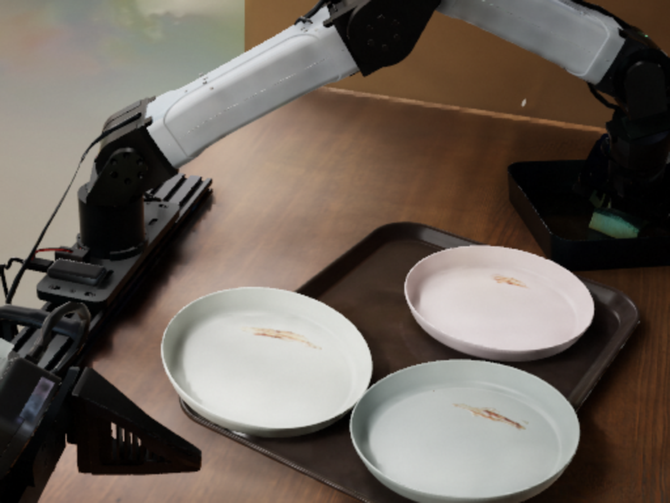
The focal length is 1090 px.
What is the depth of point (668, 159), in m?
1.143
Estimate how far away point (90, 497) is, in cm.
83.8
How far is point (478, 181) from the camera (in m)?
1.333
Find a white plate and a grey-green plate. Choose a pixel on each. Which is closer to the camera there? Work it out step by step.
White plate: pixel (476, 283), depth ≈ 111.9 cm
Grey-green plate: pixel (521, 448), depth ≈ 88.4 cm
Compare the depths: 88.4 < 111.9
Closer: grey-green plate
